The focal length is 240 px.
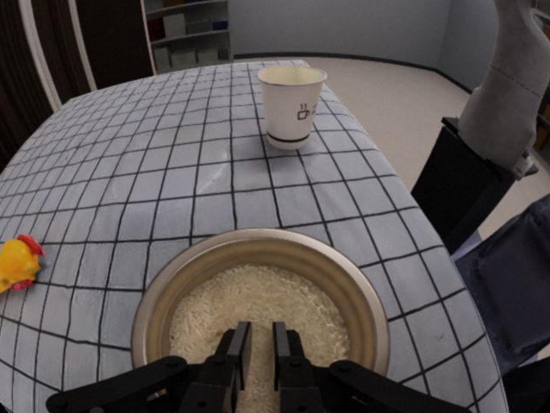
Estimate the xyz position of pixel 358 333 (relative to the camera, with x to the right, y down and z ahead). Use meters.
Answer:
(0.047, 0.072, 0.115)

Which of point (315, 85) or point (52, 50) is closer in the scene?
point (315, 85)

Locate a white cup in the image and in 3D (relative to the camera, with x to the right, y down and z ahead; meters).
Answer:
(290, 128), at (0.016, -0.083, 0.245)

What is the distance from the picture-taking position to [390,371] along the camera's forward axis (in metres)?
0.12

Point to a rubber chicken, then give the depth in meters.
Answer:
(23, 250), 0.128 meters

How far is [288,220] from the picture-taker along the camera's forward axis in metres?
0.20

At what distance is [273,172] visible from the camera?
24.5cm

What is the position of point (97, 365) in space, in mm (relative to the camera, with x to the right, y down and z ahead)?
(-128, 119, 112)

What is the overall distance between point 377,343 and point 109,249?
21.8cm

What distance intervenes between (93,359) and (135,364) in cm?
7.9

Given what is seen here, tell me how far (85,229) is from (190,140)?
17.1 centimetres

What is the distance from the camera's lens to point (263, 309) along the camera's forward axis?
13.3cm

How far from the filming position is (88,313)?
5.36 inches

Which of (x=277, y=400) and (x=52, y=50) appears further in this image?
(x=52, y=50)

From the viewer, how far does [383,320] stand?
0.348 feet

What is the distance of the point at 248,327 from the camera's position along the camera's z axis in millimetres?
113

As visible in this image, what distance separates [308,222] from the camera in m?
0.20

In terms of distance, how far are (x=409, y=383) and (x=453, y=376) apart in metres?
0.04

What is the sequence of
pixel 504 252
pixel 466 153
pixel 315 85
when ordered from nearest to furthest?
1. pixel 315 85
2. pixel 504 252
3. pixel 466 153

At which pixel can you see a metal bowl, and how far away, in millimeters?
(371, 316), 109 millimeters
